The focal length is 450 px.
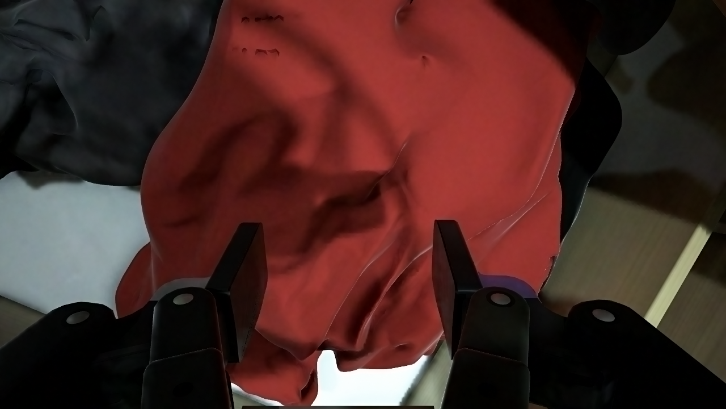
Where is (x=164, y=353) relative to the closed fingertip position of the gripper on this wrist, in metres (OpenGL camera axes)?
(-0.030, -0.014, 0.064)

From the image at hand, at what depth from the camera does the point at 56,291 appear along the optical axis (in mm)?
281

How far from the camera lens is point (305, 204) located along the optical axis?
0.619 feet

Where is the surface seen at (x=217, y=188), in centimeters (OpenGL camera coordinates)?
(-6.4, 0.7, -19.9)

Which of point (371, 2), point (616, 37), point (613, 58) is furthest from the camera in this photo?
point (613, 58)

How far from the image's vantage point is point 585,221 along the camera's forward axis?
0.325 metres

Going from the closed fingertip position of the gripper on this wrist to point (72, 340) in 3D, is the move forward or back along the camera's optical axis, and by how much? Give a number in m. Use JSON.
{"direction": "back", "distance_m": 0.060}

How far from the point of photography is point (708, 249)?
1.181 ft

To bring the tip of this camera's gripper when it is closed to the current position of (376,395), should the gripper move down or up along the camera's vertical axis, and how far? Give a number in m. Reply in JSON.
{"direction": "down", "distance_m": 0.142}

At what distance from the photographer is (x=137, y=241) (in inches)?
11.47

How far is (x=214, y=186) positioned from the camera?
200 millimetres

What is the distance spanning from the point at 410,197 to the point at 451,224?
0.280 ft

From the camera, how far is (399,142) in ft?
0.614

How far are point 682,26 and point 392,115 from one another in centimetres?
30.6

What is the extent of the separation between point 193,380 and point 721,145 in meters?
0.322

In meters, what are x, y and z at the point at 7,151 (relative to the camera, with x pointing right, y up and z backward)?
(-0.192, 0.029, -0.245)

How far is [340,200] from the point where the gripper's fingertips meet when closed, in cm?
5.5

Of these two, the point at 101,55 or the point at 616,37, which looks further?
the point at 616,37

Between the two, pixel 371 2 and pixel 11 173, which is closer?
pixel 371 2

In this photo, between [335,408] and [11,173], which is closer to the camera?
[335,408]

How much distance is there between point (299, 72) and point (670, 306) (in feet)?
1.159

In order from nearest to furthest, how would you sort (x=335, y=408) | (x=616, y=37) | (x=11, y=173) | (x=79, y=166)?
(x=335, y=408)
(x=79, y=166)
(x=11, y=173)
(x=616, y=37)

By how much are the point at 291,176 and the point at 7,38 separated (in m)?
0.141

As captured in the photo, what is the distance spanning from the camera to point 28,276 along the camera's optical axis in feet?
0.901

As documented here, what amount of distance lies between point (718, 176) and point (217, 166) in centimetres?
27.8

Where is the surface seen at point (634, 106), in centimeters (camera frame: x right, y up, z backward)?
(20.8, 7.5, -34.6)

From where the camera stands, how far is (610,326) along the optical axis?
8.4 cm
